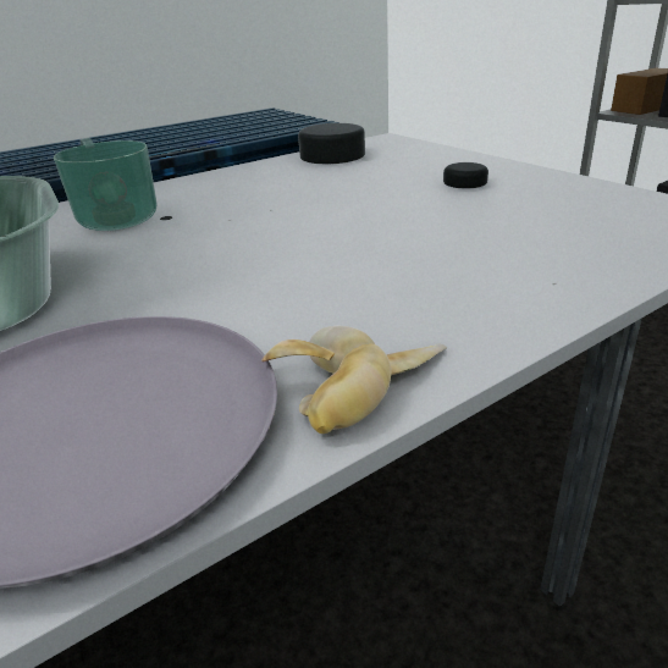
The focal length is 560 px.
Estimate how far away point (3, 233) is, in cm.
66.4
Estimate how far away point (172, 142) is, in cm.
109.4
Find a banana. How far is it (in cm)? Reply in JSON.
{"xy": [351, 349], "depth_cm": 41.3}
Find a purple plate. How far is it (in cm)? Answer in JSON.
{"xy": [89, 406], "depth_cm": 41.9}
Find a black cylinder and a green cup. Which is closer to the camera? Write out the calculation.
Black cylinder: at (352, 147), depth ≈ 100.6 cm
Green cup: at (101, 194), depth ≈ 72.1 cm
Depths: 72.1 < 100.6
Closer: green cup
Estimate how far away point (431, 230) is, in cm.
70.7
